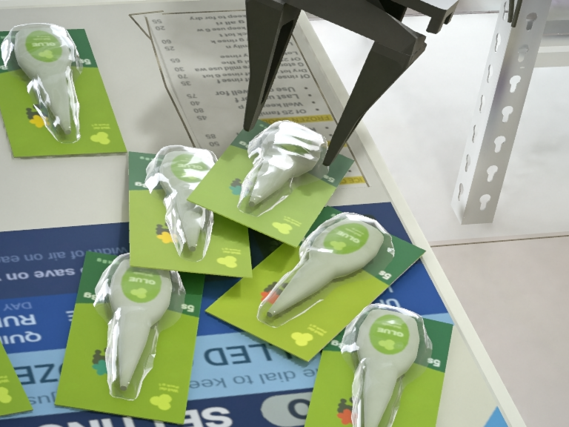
is the camera less than 2.1 metres away from the spot at pixel <167, 86>
Return a boolean.
Answer:
true
is the camera less than 0.79 metres away from the green glue packet at <39, 76>
Return a boolean.
Answer:
false
is the camera less than 2 metres away from the spot at pixel <444, 15>
Return a boolean.
Answer:
true
